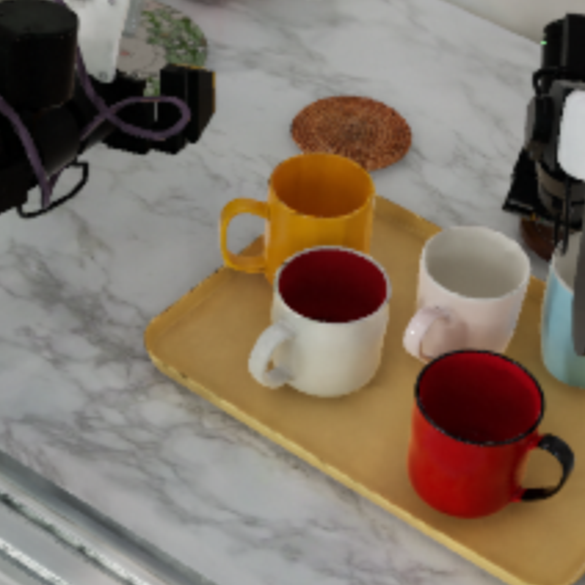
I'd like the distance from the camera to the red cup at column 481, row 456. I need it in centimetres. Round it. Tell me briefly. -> Roughly 93 cm.
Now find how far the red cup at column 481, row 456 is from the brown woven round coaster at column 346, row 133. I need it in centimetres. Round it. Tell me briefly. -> Straight line: 45 cm.
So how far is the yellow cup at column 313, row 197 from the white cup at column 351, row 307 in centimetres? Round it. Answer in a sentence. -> I get 10 cm.
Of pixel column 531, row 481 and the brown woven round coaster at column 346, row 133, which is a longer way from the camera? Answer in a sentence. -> It's the brown woven round coaster at column 346, row 133.
